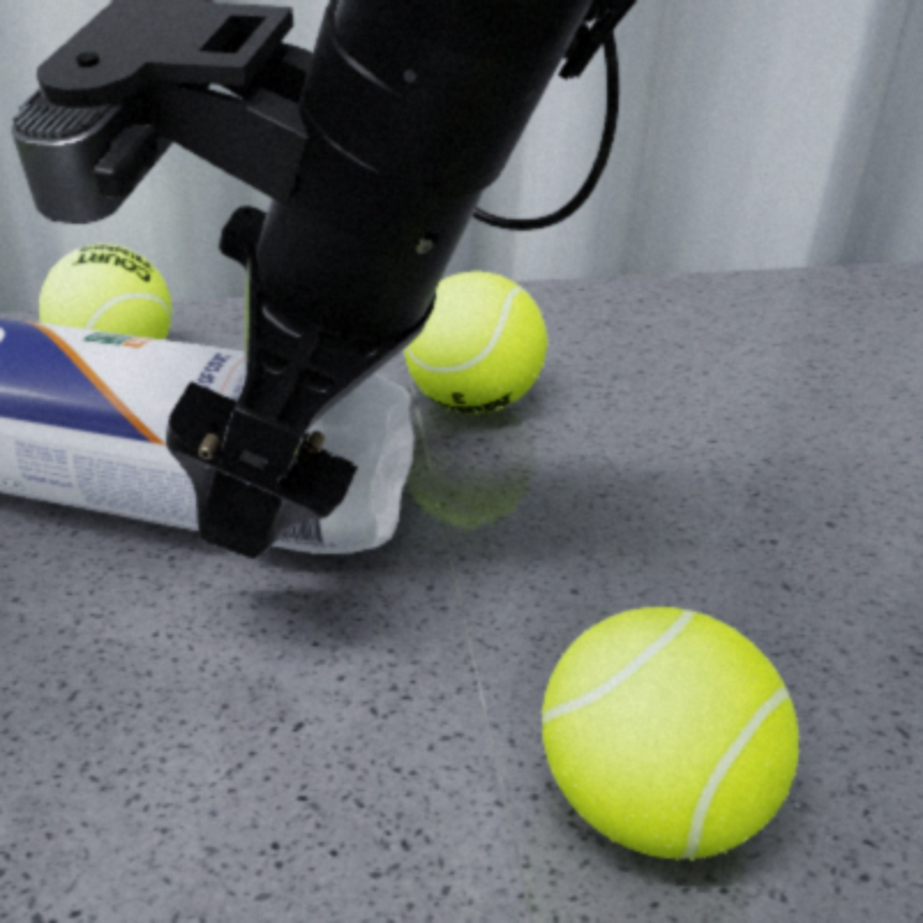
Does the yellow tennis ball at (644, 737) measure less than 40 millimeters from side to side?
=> nope
